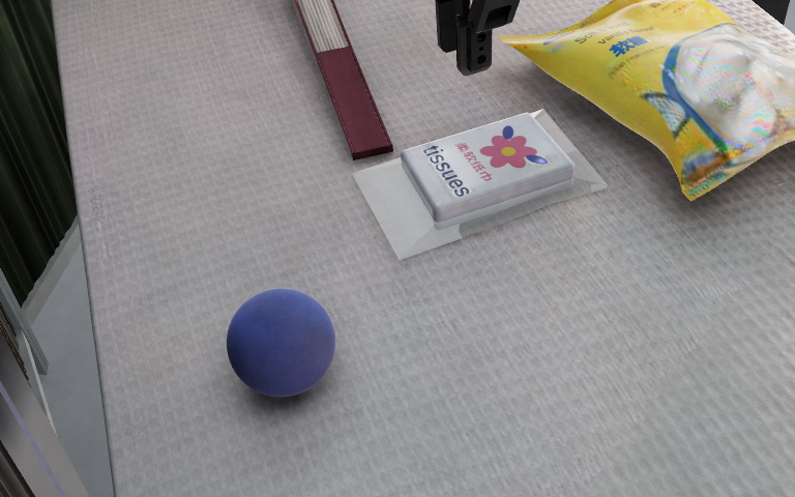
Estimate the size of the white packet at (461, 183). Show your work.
Actual size ~ 15.7 cm
Opposite edges: (373, 215), (574, 144)
Size in the image = sqrt((574 - 373)**2 + (215 - 144)**2) = 213 px
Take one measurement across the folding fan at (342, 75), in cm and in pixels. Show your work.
Actual size ~ 3.5 cm
Opposite edges: (323, 83), (361, 68)
Size in the image = sqrt((361 - 323)**2 + (83 - 68)**2) = 41 px
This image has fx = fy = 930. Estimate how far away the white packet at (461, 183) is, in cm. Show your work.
Depth = focal length * actual size / size in the image = 930 * 15.7 / 213 = 68.5 cm
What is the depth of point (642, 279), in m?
0.58
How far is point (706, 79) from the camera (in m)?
0.65
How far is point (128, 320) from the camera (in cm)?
59.1
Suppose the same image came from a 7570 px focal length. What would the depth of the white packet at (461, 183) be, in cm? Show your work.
Depth = focal length * actual size / size in the image = 7570 * 15.7 / 213 = 558.0 cm
